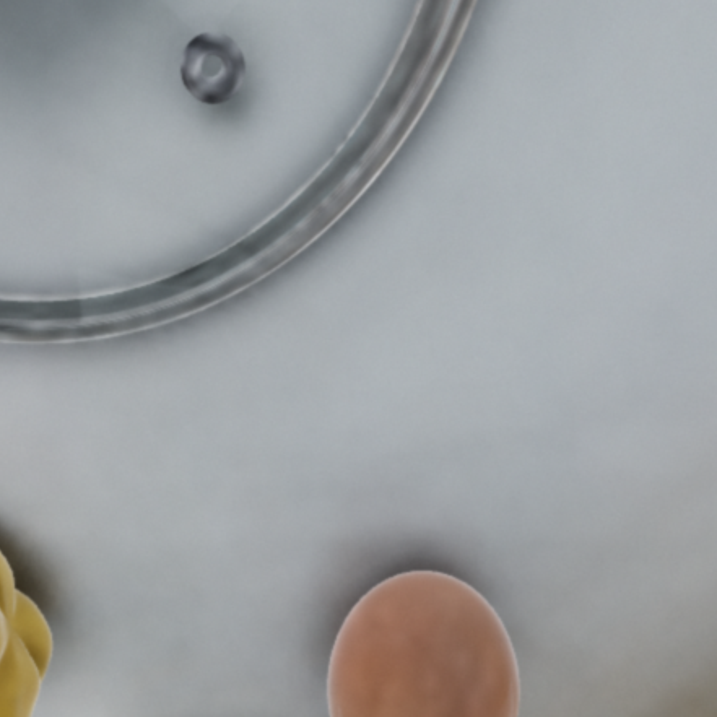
**Question:** How far is the surface at (602, 623) from where the picture was taken?
**Answer:** 7.6 inches.

**Question:** how far is it the surface at (517, 207) to the brown egg at (387, 686)
**Answer:** 4.0 inches.

**Question:** how far is the surface at (602, 623) from the surface at (52, 630) in real life
**Answer:** 5.8 inches.

**Question:** Need the farther of the surface at (553, 418) and the surface at (701, 628) from the camera.
**Answer:** The surface at (701, 628).

**Question:** Which is closer: the surface at (517, 207), the surface at (52, 630)?
**Answer:** The surface at (517, 207).

**Question:** Calculate the distance from the surface at (548, 343) to the surface at (553, 418).
**Answer:** 0.7 inches.

